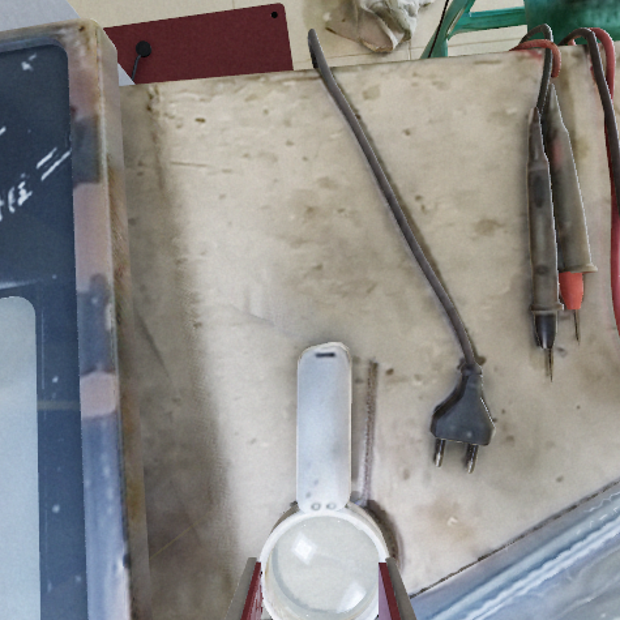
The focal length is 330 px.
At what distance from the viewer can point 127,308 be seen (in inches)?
5.95

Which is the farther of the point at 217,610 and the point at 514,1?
the point at 514,1

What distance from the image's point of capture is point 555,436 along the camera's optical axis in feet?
0.619

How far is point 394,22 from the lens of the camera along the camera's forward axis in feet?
2.836

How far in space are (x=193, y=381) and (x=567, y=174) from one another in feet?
0.807

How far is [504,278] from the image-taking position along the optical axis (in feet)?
0.629

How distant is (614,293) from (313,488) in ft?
0.647

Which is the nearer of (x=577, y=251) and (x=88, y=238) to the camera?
(x=88, y=238)

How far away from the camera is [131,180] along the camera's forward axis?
203 millimetres

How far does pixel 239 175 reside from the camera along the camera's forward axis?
20.0cm

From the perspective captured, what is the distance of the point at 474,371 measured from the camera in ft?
0.589

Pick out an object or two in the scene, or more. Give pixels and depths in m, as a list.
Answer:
- white magnifying glass [320,552]: 0.179 m
- dark grey power plug [462,414]: 0.179 m
- dark test probe [547,294]: 0.180 m

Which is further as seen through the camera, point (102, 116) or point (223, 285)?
point (223, 285)

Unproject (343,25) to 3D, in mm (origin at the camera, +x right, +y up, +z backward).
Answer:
(97, 786, -908)

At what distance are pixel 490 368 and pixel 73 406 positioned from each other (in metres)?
0.210

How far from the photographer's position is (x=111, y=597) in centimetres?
12.4

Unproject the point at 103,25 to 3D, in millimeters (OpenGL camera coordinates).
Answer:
(-568, 788, -937)

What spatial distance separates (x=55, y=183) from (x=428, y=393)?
0.218 metres
